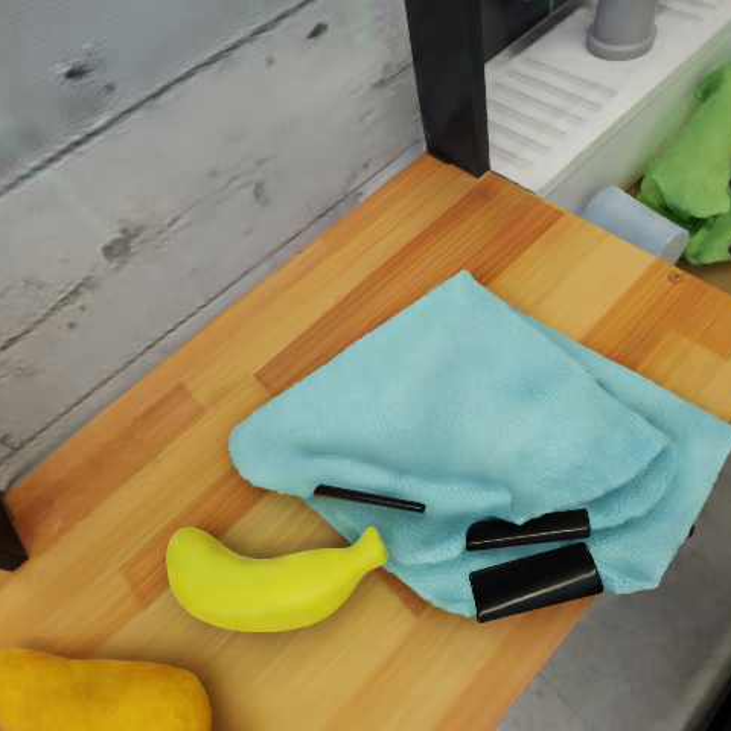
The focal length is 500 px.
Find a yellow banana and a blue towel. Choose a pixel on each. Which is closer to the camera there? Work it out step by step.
Yellow banana: at (294, 582), depth ≈ 19.0 cm
Blue towel: at (603, 471), depth ≈ 21.2 cm
Depths: 19.0 < 21.2
Closer to the camera: yellow banana
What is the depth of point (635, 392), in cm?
23.6
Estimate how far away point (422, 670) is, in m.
0.20
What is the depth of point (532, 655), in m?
0.19
